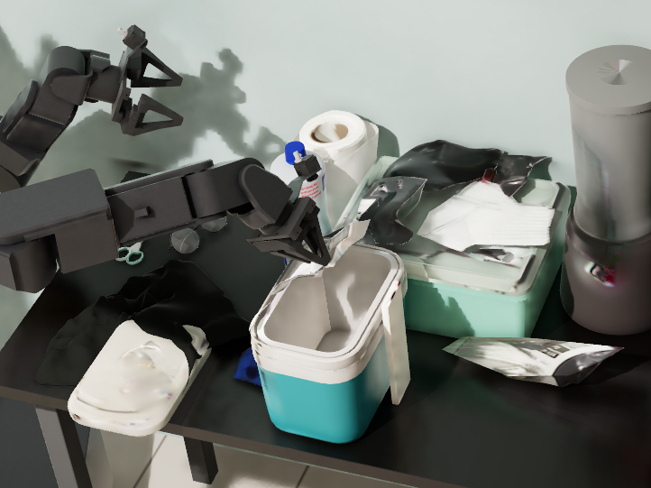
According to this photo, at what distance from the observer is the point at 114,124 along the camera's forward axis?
310.1 centimetres

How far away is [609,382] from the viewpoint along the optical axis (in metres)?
2.64

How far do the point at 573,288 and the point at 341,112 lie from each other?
18.66 inches

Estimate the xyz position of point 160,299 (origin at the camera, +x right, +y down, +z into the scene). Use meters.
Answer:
(-0.264, 0.088, 2.867)

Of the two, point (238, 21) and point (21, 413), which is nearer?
point (238, 21)

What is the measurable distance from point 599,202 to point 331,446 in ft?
1.71

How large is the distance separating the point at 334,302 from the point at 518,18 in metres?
0.51

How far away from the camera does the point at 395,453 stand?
2.57 m

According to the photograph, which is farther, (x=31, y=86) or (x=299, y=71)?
(x=299, y=71)

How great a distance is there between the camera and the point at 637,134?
2.49 meters

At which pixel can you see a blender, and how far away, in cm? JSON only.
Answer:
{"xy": [602, 105], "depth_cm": 246.0}

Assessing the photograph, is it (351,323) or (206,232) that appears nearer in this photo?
(351,323)

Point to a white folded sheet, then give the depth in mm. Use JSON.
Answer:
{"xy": [520, 223], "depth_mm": 2694}

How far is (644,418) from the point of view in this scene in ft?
8.45

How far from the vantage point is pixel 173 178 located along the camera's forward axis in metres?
2.33

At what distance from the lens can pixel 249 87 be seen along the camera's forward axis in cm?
293.4

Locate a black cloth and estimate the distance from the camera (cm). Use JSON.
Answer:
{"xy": [71, 353], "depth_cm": 277.6}

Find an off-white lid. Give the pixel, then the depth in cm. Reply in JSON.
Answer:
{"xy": [141, 407], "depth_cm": 262.9}

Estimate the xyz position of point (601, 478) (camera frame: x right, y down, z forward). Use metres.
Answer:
(0.383, 0.325, 2.497)

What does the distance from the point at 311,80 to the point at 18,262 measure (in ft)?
2.54

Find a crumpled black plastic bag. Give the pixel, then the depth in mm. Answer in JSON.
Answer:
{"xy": [380, 203], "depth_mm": 2750}

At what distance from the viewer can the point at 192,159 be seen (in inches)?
121.54
